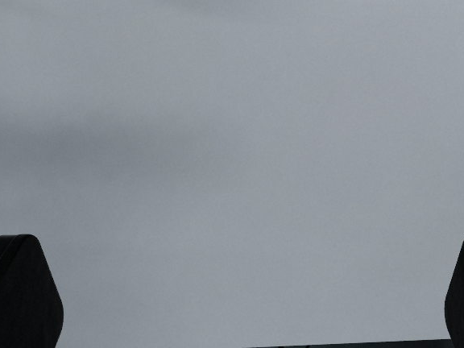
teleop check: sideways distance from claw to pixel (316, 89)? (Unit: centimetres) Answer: 4.4 centimetres right
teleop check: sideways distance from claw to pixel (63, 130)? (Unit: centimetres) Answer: 17.9 centimetres left
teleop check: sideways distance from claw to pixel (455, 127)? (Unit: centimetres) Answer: 18.9 centimetres right
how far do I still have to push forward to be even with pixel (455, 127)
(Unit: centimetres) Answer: 36.0 centimetres
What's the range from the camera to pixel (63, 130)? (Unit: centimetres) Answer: 41.7 centimetres
